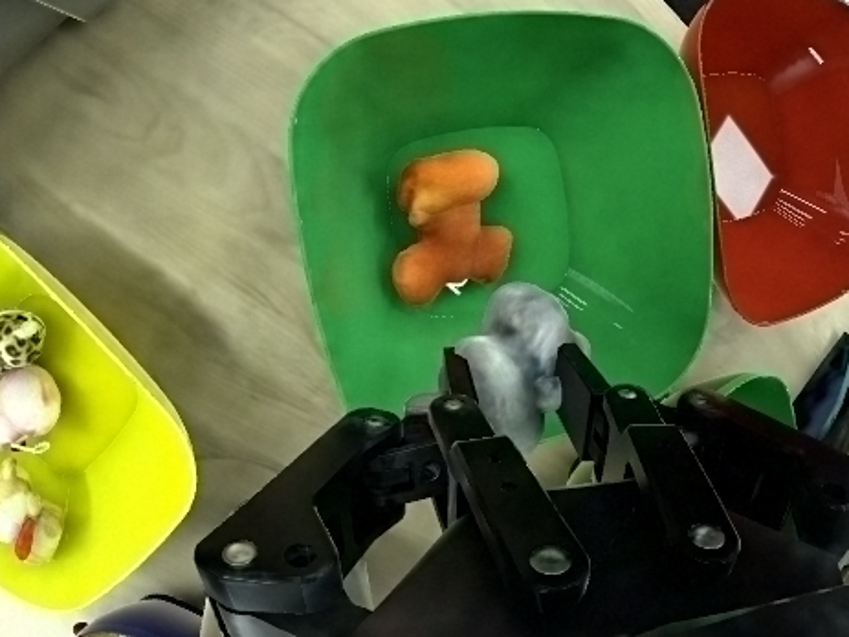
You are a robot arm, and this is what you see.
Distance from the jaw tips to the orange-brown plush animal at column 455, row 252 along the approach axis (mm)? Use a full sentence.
Looking down the gripper's axis, the fingertips are behind the orange-brown plush animal at column 455, row 252 by 108 mm.
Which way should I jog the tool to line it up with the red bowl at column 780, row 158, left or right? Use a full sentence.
With respect to the fingers, the red bowl at column 780, row 158 is located on the right.
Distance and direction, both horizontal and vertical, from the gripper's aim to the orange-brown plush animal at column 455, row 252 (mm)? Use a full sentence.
Before approaching the orange-brown plush animal at column 455, row 252, the arm must first move 8 mm left and 19 mm up.
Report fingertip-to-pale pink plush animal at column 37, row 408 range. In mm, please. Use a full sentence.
The pale pink plush animal at column 37, row 408 sits 255 mm from the gripper's fingertips.
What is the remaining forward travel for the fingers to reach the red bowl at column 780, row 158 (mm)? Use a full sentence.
Along the tool axis, the red bowl at column 780, row 158 sits beyond the tool tip by 181 mm.
